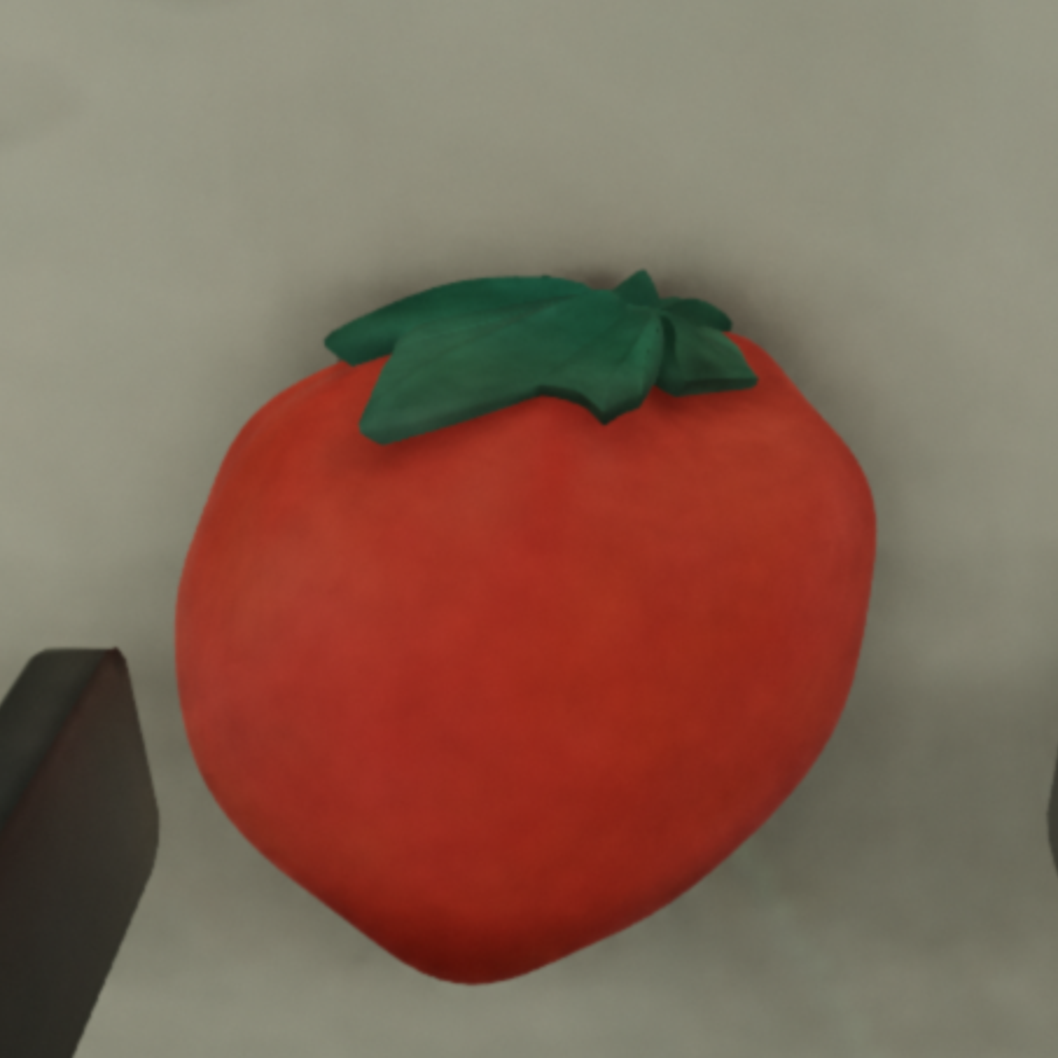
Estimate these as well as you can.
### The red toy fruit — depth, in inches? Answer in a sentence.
The red toy fruit sits 3.3 inches from the camera.

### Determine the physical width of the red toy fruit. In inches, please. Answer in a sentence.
The estimated width of the red toy fruit is 2.0 inches.

